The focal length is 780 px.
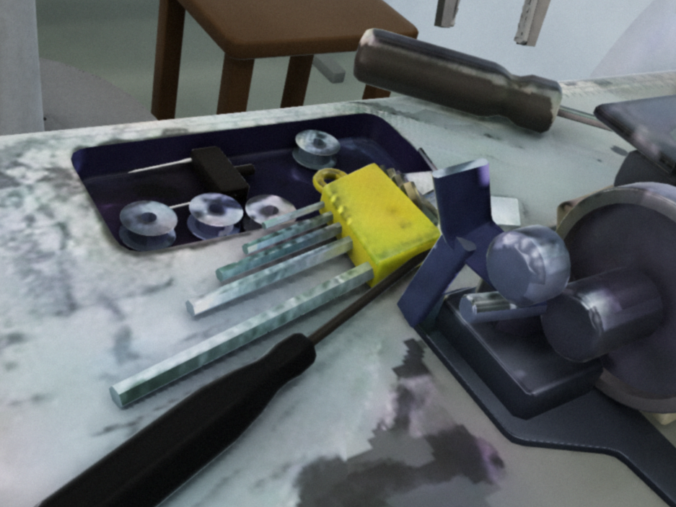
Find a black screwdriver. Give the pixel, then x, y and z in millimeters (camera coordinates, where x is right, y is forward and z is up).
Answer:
[146, 464], at (-48, 193, -53)

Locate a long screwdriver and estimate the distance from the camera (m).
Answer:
(462, 93), 0.401 m

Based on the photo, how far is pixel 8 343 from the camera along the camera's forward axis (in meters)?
0.235

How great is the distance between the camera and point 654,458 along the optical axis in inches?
9.96

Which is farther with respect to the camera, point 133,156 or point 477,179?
point 133,156

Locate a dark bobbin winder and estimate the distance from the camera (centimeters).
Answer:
[526, 352], 26.0 centimeters

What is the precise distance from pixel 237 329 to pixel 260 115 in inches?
5.96

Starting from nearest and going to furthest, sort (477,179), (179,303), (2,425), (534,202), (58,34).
(2,425)
(477,179)
(179,303)
(534,202)
(58,34)

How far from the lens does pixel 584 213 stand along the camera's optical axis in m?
0.259

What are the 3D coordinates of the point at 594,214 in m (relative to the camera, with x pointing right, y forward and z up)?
(0.087, 0.263, 0.013)

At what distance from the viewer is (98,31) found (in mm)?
2072

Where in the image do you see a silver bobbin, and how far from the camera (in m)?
(204, 214), 0.311 m

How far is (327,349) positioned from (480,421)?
0.182ft

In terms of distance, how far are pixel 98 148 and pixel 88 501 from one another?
179 millimetres

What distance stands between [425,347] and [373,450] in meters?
0.051

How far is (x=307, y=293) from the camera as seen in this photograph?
267mm

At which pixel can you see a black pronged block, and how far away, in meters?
(229, 183), 0.332 meters

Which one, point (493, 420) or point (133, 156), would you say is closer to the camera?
point (493, 420)

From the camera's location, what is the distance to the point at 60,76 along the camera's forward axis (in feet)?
3.994

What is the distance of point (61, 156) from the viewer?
311mm

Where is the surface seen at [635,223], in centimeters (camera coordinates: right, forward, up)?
(9.6, 25.0, 1.0)

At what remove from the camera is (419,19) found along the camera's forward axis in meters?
2.264
